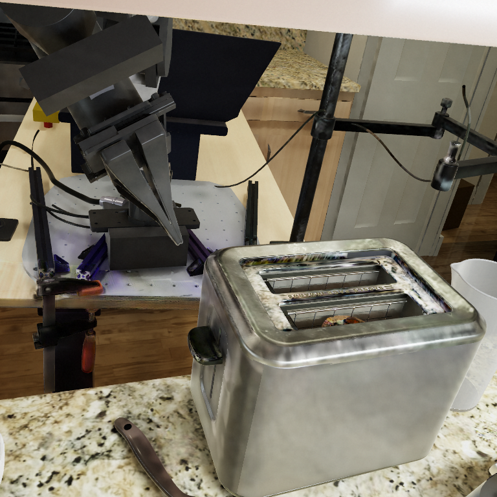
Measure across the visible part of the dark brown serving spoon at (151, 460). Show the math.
Actual span ≈ 1.8 cm
Edge pixels: (143, 468), (157, 456)
Span in pixels = √((157 − 143)² + (468 − 456)²) = 18 px
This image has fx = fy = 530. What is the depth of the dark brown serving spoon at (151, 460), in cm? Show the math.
Depth = focal length × actual span ÷ span in pixels = 530 × 1.8 ÷ 18 = 53.0 cm
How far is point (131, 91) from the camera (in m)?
0.429
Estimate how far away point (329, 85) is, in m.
0.932
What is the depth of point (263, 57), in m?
1.216
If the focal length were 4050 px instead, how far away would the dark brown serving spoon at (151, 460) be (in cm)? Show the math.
Depth = focal length × actual span ÷ span in pixels = 4050 × 1.8 ÷ 18 = 405.0 cm
